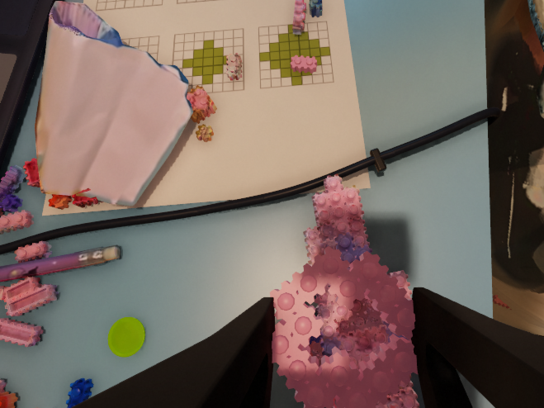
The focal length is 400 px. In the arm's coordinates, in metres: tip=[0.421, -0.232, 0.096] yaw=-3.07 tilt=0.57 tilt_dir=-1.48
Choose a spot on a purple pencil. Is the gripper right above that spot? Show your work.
Purple pencil: pixel (98, 258)
Spot straight below the gripper: (334, 304)
Offset right in the image ≈ -0.126 m
Offset up in the image ≈ 0.023 m
Image right, in the arm's axes = (cos(yaw), sin(yaw)) = (cos(-3.07), sin(-3.07)) = (-0.997, -0.072)
Image up, in the arm's axes = (-sin(yaw), cos(yaw)) = (0.072, -0.997)
Move = offset right × image right + offset up × image up = -0.126 × (-0.997, -0.072) + 0.023 × (0.072, -0.997) = (0.127, -0.014) m
Target = tip + move = (0.421, -0.232) + (0.127, -0.014) = (0.548, -0.246) m
Length of the move = √(0.127² + (-0.014)²) = 0.128 m
Lined up (within 0.02 m)? 0.128 ≥ 0.02, so no
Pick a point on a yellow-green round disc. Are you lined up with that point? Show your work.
Yellow-green round disc: pixel (123, 331)
Spot straight below the gripper: (334, 304)
Offset right in the image ≈ -0.110 m
Offset up in the image ≈ -0.014 m
Image right, in the arm's axes = (cos(yaw), sin(yaw)) = (cos(-3.07), sin(-3.07)) = (-0.997, -0.072)
Image up, in the arm's axes = (-sin(yaw), cos(yaw)) = (0.072, -0.997)
Move = offset right × image right + offset up × image up = -0.110 × (-0.997, -0.072) + (-0.014) × (0.072, -0.997) = (0.109, 0.022) m
Target = tip + move = (0.421, -0.232) + (0.109, 0.022) = (0.530, -0.210) m
Length of the move = √(0.109² + 0.022²) = 0.111 m
Lined up (within 0.02 m)? 0.111 ≥ 0.02, so no
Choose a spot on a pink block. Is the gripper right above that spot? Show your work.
Pink block: pixel (27, 252)
Spot straight below the gripper: (334, 304)
Offset right in the image ≈ -0.166 m
Offset up in the image ≈ 0.027 m
Image right, in the arm's axes = (cos(yaw), sin(yaw)) = (cos(-3.07), sin(-3.07)) = (-0.997, -0.072)
Image up, in the arm's axes = (-sin(yaw), cos(yaw)) = (0.072, -0.997)
Move = offset right × image right + offset up × image up = -0.166 × (-0.997, -0.072) + 0.027 × (0.072, -0.997) = (0.167, -0.015) m
Target = tip + move = (0.421, -0.232) + (0.167, -0.015) = (0.588, -0.247) m
Length of the move = √(0.167² + (-0.015)²) = 0.168 m
Lined up (within 0.02 m)? 0.168 ≥ 0.02, so no
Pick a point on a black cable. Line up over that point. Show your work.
Black cable: pixel (296, 190)
Spot straight below the gripper: (334, 304)
Offset right in the image ≈ -0.020 m
Offset up in the image ≈ 0.059 m
Image right, in the arm's axes = (cos(yaw), sin(yaw)) = (cos(-3.07), sin(-3.07)) = (-0.997, -0.072)
Image up, in the arm's axes = (-sin(yaw), cos(yaw)) = (0.072, -0.997)
Move = offset right × image right + offset up × image up = -0.020 × (-0.997, -0.072) + 0.059 × (0.072, -0.997) = (0.024, -0.057) m
Target = tip + move = (0.421, -0.232) + (0.024, -0.057) = (0.445, -0.289) m
Length of the move = √(0.024² + (-0.057)²) = 0.062 m
Lined up to begin with (within 0.02 m)? 0.062 ≥ 0.02, so no
